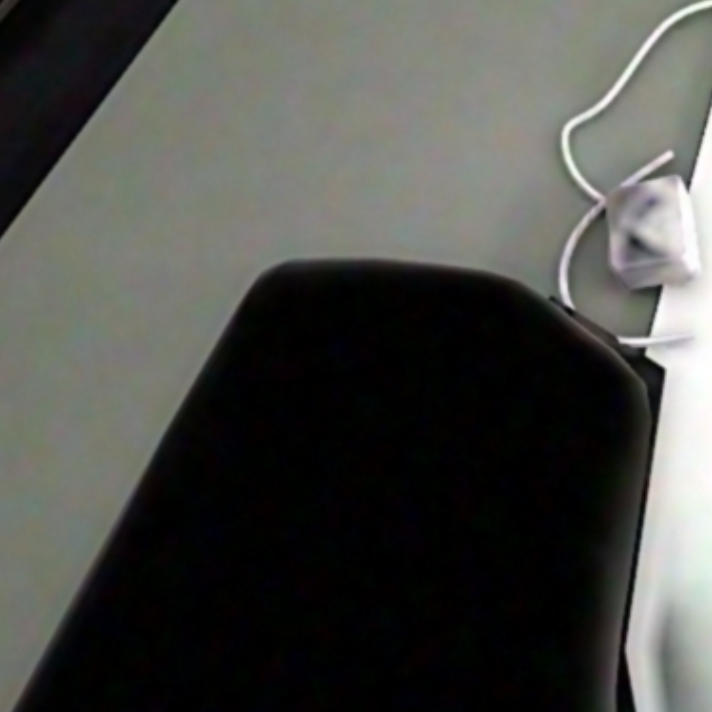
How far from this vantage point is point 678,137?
0.291m

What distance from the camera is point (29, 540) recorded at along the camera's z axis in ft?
1.391

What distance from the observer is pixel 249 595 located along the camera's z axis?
0.219 m

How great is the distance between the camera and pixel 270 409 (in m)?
0.243

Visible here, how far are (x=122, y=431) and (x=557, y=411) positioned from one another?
0.301 meters

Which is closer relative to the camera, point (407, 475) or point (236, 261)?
point (407, 475)

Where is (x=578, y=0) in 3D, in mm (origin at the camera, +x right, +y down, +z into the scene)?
(162, -257, 351)

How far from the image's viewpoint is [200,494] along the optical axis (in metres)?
0.251

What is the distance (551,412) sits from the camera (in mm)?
213

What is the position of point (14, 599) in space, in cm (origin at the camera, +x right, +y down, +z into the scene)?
(-19.0, 13.1, 41.4)

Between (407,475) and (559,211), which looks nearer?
(407,475)

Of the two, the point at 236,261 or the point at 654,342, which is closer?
the point at 654,342

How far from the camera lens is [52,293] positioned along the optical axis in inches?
19.70

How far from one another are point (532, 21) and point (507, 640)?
381 mm

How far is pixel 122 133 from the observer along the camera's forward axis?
0.539 m

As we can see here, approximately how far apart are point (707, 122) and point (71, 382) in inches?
17.89

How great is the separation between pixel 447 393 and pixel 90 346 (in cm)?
32.7
